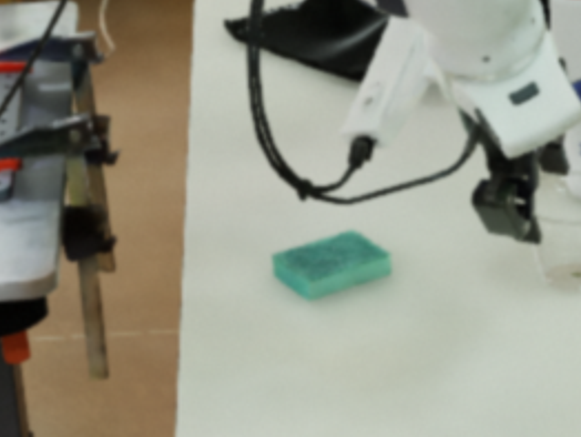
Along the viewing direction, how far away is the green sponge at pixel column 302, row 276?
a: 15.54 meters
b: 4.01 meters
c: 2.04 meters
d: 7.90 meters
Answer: c: 2.04 meters
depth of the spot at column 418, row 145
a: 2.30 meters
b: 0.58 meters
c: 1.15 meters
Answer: a: 2.30 meters
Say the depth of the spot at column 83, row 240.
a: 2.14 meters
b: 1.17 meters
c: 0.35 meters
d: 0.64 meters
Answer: a: 2.14 meters
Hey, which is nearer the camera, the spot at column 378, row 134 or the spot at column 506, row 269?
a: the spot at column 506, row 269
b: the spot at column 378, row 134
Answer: b: the spot at column 378, row 134
